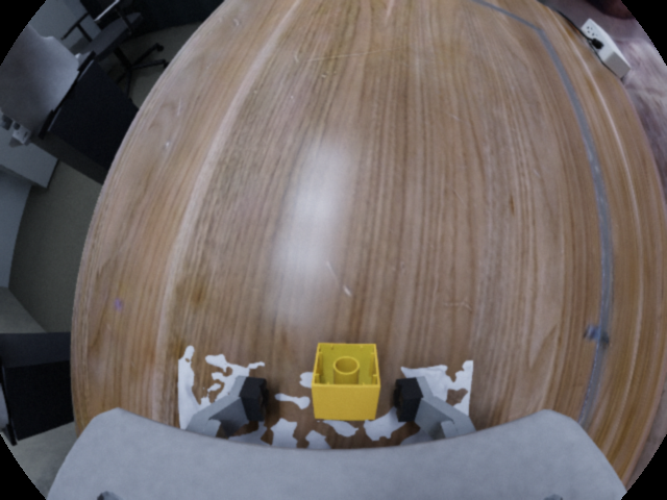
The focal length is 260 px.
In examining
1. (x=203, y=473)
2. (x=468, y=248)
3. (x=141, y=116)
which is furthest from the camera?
(x=141, y=116)

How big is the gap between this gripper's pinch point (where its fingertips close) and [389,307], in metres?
0.056

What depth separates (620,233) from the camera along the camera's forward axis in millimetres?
156

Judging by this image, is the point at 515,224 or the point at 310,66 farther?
the point at 310,66

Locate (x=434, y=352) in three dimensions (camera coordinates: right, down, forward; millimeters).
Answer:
(60, 62, 142)

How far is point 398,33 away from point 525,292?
258 mm

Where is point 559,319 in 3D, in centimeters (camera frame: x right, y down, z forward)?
(17.2, 5.3, 14.3)

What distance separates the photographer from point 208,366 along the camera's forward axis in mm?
140

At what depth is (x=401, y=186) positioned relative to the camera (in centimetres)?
16.0

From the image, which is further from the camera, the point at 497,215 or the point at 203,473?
the point at 497,215

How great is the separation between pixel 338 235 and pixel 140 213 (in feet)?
0.489

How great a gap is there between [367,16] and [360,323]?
0.296 metres

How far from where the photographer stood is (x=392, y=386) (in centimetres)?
13.8

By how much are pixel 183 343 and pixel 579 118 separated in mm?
441

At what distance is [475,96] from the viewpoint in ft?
0.583

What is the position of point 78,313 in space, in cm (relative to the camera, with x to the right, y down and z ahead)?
(-21.7, 5.4, 14.4)

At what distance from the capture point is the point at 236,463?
0.060m

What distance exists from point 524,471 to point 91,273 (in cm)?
28.6

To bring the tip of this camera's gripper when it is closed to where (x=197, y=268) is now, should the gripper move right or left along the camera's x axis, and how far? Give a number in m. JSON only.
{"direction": "left", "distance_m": 0.085}

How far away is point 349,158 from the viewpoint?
0.538 ft

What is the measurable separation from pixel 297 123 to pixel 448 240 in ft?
0.425

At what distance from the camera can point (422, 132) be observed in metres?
0.169

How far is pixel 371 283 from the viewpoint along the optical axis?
5.88 inches

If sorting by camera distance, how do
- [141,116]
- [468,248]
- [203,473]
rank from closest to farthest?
[203,473] → [468,248] → [141,116]

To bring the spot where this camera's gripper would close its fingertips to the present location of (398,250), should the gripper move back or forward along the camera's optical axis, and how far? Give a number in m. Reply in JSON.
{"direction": "forward", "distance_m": 0.031}

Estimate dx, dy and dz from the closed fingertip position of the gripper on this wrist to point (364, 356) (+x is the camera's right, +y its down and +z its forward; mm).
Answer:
(18, -12, 15)
